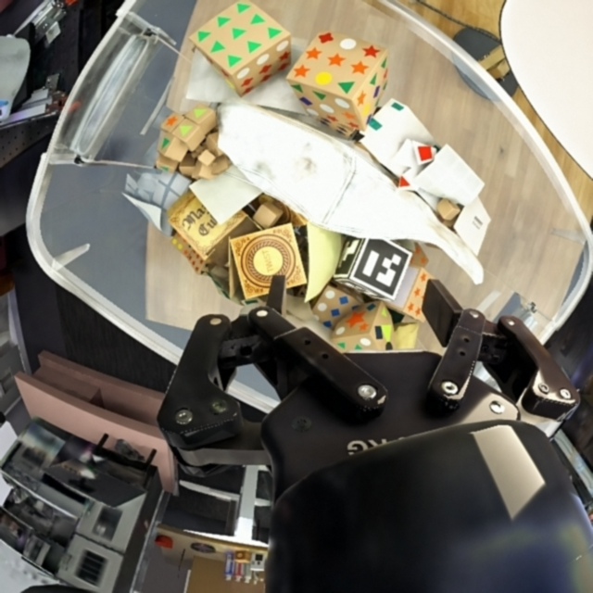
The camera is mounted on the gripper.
| dist the tan patterned cube located at <327, 82> to the white plastic bag located at <270, 145> (cm) | 6.4 |
| depth to the white plastic bag located at <270, 145> (cm) | 19.8 |
| far object the tan patterned cube located at <327, 82> vs the puzzle box located at <258, 268> | puzzle box |
| closest to lens, the spot at pixel <139, 441> or the spot at pixel <280, 68> | spot at pixel <280, 68> |
| the spot at pixel <146, 529> vs the spot at pixel <348, 410> closest | spot at pixel <348, 410> |
| depth at the spot at pixel <72, 454> (cm) | 118.8 |
